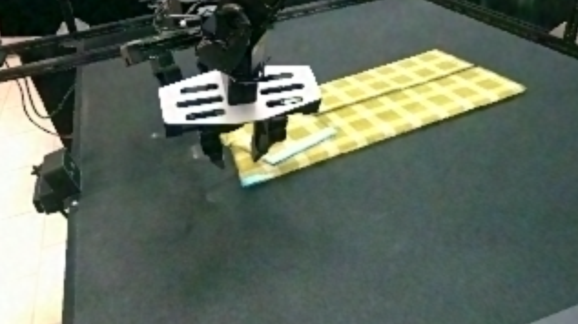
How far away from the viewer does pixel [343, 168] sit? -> 0.556 m.
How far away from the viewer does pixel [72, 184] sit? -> 0.536 m.
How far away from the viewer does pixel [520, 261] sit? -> 0.431 m.
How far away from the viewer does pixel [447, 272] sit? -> 0.427 m.
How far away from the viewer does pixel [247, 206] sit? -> 0.514 m.
